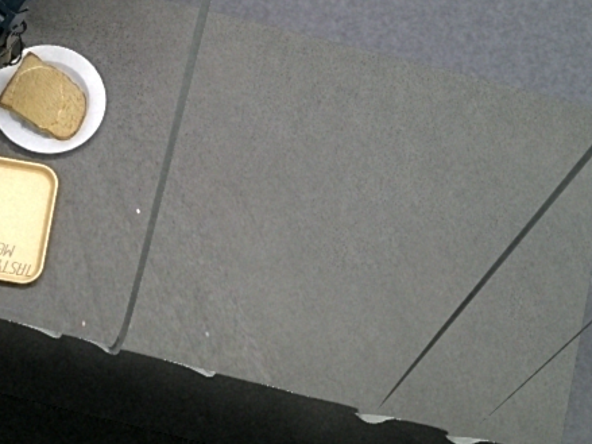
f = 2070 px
depth from camera for point (457, 230) Answer: It's about 371 cm away.
If I'm looking through this camera, how far away is the bread slice at (46, 104)? Answer: 364 cm, roughly.
What's the depth of point (329, 432) in this frame? Answer: Roughly 357 cm.
Say the depth of point (298, 238). Answer: Estimated at 366 cm.
